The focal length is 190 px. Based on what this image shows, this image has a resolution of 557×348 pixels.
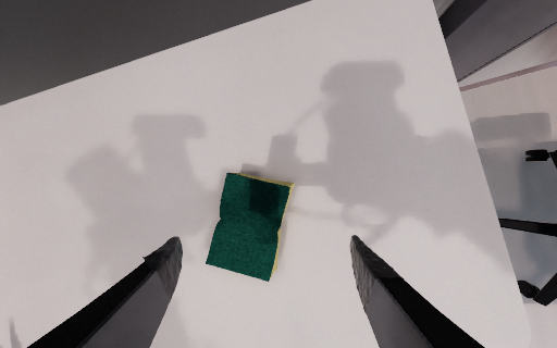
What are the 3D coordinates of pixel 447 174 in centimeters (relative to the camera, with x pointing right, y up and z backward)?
(18.5, -0.1, -21.2)

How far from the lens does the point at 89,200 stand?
25.2 centimetres

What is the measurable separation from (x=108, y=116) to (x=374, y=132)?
33.1 centimetres

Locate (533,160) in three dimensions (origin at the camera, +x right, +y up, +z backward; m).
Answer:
(1.044, 0.056, -0.796)

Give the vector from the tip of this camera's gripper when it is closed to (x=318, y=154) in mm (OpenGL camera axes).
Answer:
(52, 63, -121)

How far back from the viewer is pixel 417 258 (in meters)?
0.214

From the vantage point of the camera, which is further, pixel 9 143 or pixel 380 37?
pixel 9 143

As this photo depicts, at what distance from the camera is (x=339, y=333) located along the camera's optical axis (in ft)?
0.724

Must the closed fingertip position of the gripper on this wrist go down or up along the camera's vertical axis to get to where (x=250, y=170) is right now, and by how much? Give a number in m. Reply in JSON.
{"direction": "up", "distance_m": 0.045}

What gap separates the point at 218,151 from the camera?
23.7 cm

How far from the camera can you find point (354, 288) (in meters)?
0.220

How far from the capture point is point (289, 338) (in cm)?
22.6

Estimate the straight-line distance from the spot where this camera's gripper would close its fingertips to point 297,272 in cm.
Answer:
14.5

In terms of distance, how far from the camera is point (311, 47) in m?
0.228

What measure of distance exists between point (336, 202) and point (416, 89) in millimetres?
154

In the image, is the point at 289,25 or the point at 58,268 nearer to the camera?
the point at 289,25

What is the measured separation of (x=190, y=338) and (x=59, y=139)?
0.307m

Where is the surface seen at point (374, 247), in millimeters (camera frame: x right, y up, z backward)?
(108, -82, -218)

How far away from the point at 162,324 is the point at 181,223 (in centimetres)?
12.7

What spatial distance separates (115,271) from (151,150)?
0.160 m

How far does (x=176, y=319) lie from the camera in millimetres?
239

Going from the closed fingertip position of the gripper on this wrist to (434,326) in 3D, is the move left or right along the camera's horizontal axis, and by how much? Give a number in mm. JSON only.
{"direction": "right", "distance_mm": 53}

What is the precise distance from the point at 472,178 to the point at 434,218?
5.8 centimetres

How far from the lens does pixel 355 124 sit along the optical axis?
222mm
